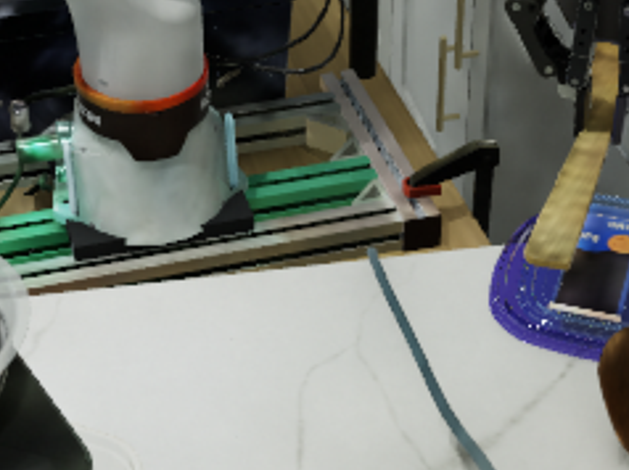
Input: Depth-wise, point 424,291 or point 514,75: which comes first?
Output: point 424,291
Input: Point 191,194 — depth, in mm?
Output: 1477
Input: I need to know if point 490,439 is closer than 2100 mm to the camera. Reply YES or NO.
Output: YES
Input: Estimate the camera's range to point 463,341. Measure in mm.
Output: 1132
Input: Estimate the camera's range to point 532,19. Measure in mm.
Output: 1012
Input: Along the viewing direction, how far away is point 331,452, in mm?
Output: 1043
